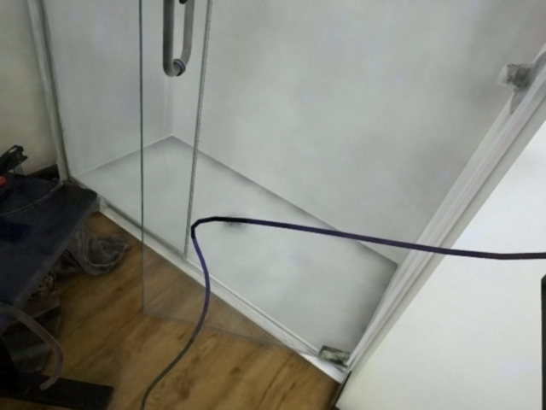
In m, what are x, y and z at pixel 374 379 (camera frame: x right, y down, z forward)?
(0.270, 0.466, 0.996)

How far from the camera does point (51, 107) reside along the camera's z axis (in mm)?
1557

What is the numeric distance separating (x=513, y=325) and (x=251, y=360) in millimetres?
863

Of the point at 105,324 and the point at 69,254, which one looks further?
the point at 69,254

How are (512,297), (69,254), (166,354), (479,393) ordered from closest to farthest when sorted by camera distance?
(512,297) < (479,393) < (166,354) < (69,254)

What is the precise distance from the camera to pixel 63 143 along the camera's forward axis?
1.661 metres

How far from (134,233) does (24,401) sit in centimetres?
72.2

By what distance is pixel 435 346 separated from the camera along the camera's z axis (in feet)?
2.740

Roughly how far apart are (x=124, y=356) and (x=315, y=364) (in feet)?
2.150

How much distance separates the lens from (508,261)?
0.662 m

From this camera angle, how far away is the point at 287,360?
1.339 meters

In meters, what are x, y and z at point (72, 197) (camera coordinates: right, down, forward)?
(-0.371, -0.013, 0.691)

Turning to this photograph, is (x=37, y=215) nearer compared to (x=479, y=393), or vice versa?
(x=37, y=215)

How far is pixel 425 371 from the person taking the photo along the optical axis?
885mm

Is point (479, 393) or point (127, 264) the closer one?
point (479, 393)

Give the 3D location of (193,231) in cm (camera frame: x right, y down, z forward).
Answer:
(-7.4, 2.4, 34.7)

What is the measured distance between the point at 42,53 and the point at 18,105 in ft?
0.724

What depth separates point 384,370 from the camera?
0.959 metres

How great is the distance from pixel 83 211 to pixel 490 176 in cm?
77.8

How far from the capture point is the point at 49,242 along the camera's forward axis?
60.4 centimetres

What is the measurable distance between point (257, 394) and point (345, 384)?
0.957ft

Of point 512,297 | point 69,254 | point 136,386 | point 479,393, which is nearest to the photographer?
point 512,297

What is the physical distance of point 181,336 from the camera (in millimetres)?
1324
